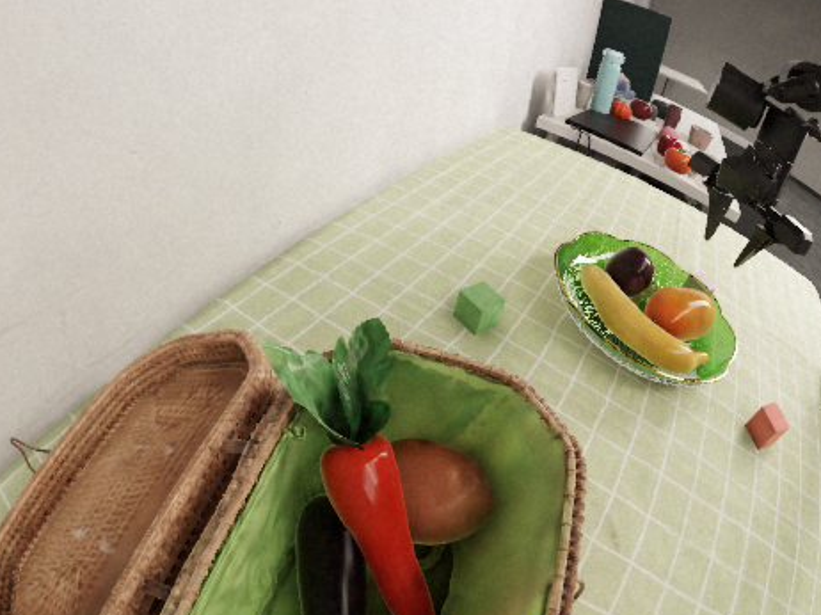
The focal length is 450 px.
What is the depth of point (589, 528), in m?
0.295
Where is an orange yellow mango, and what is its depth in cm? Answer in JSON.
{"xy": [697, 308], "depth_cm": 38.6}
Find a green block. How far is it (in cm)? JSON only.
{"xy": [473, 304], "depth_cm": 40.9}
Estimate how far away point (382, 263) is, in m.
0.499
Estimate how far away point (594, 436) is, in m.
0.352
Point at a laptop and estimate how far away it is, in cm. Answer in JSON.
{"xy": [624, 137], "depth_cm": 96.0}
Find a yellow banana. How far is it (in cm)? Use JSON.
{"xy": [677, 351], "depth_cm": 36.9}
